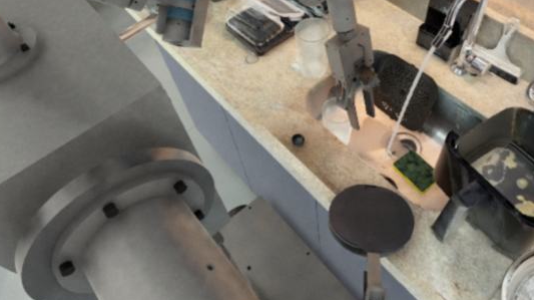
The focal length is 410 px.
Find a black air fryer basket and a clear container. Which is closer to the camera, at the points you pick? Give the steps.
Black air fryer basket: at (500, 180), depth ≈ 85.4 cm
Clear container: at (242, 20), depth ≈ 111.9 cm
Comparison: 85.4 < 111.9
Closer: black air fryer basket
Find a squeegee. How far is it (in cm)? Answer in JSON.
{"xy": [504, 64], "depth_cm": 100.3}
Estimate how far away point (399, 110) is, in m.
1.139
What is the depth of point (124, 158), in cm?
31.2
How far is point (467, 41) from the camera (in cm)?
96.5
